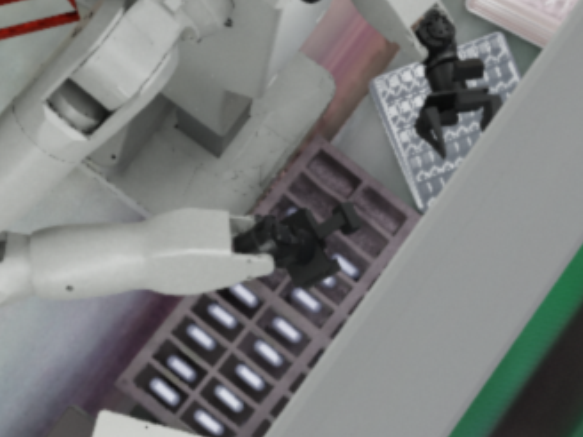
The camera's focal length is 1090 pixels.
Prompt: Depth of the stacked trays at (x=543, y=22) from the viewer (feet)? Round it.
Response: 6

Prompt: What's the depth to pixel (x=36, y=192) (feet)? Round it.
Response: 4

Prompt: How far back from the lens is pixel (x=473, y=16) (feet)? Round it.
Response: 6

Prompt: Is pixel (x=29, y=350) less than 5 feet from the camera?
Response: no

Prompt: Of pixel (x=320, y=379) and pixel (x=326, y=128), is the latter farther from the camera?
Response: yes

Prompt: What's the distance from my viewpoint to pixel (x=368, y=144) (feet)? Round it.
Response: 6

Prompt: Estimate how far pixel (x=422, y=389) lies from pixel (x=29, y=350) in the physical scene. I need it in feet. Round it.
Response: 6

